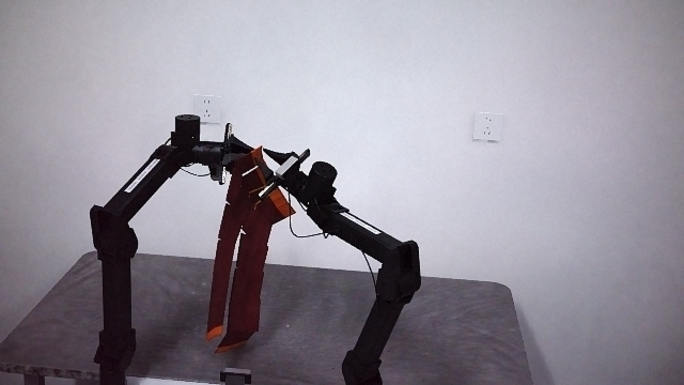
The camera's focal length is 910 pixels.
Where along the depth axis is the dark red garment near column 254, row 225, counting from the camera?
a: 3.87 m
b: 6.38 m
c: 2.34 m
c: 2.34 m
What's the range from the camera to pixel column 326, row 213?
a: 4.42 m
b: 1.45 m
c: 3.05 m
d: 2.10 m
d: 2.10 m
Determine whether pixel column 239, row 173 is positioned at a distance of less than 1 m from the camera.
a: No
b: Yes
a: No
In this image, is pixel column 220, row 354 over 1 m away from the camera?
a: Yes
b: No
a: Yes
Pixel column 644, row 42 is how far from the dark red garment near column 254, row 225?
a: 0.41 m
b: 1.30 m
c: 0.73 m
b: 1.30 m
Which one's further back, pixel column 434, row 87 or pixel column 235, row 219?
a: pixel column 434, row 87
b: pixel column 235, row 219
a: pixel column 434, row 87
